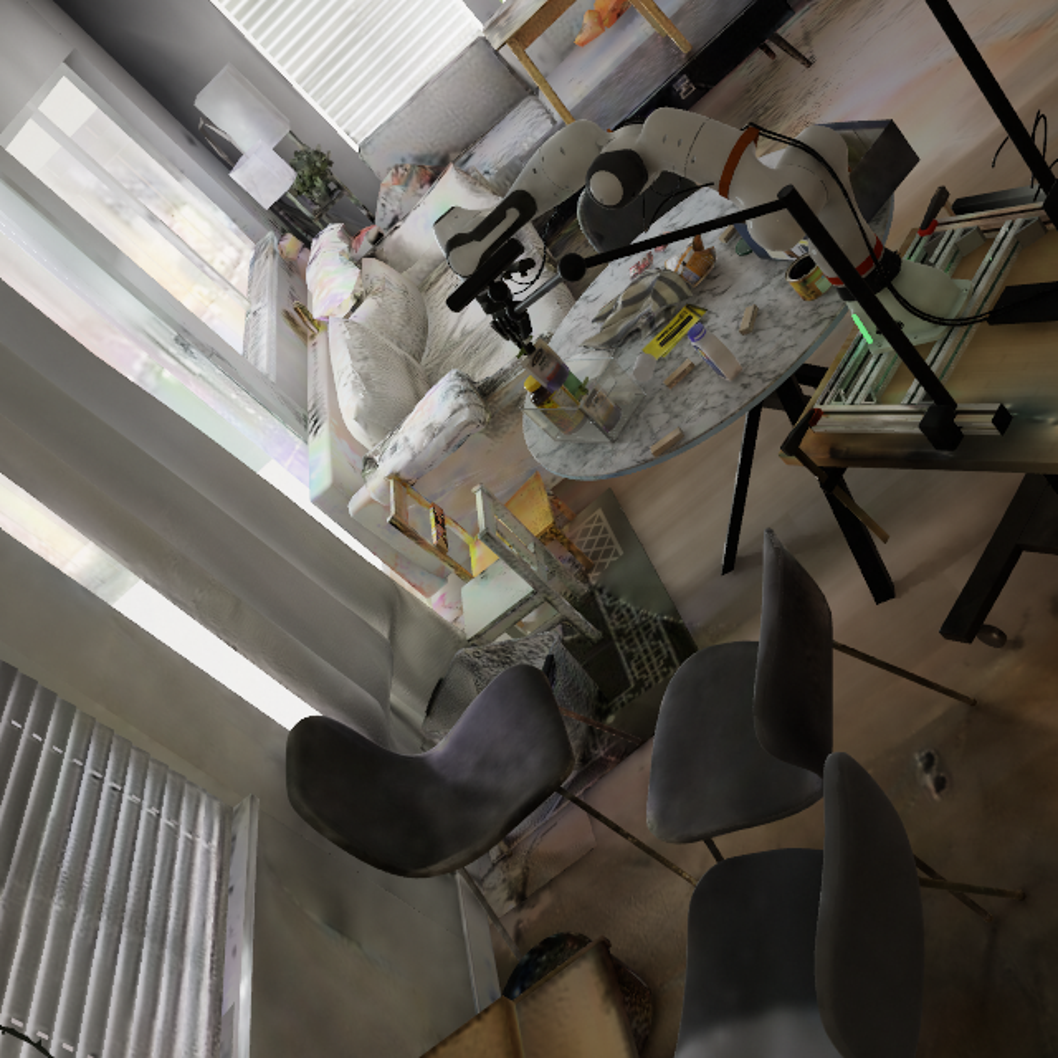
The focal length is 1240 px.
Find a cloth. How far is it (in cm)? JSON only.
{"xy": [652, 296], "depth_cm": 295.9}
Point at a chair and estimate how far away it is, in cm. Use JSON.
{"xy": [524, 738], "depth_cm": 285.2}
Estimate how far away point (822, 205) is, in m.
2.164
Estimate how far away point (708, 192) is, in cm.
327.9
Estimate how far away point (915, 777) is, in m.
2.616
